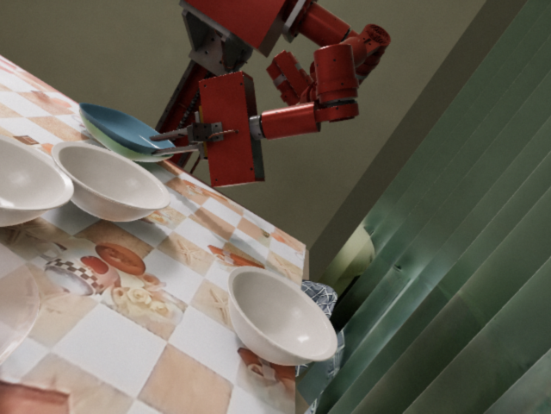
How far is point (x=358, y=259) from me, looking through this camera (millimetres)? 1443 mm
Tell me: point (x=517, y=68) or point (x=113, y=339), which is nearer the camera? point (x=113, y=339)
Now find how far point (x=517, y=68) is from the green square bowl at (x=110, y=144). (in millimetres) 1243 mm
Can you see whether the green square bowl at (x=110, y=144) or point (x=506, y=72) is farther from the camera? point (x=506, y=72)
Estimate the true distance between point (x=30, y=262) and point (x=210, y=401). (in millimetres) 190 mm
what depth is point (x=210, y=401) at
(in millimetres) 314 mm
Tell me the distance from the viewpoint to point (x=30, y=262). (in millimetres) 333 mm
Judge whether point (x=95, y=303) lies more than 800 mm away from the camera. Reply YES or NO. NO
